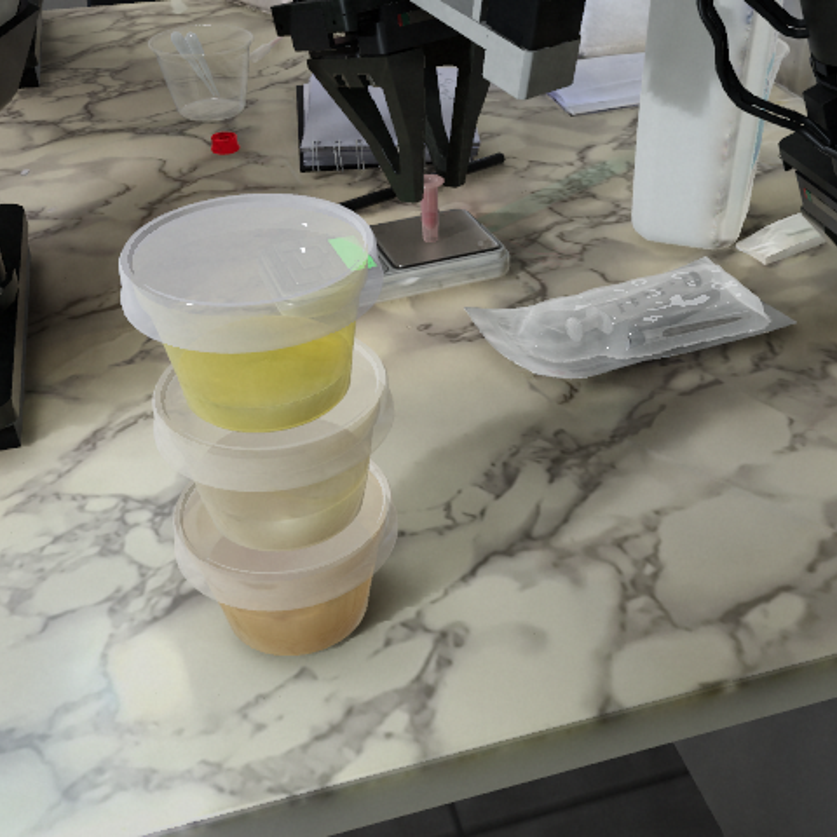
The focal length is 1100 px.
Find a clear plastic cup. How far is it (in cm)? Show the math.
Position in the image: (227, 58)
Opposite edges: (162, 72), (247, 72)
Size in pixels = 247 − 162 = 85 px
Real size ≈ 5.5 cm
Distance = focal length × real size ÷ size in pixels = 1100 × 5.5 ÷ 85 = 71.2 cm
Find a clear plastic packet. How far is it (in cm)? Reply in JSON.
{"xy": [569, 330], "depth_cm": 49.9}
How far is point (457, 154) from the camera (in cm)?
54.4
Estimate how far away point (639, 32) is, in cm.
85.6
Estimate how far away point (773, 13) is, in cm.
41.3
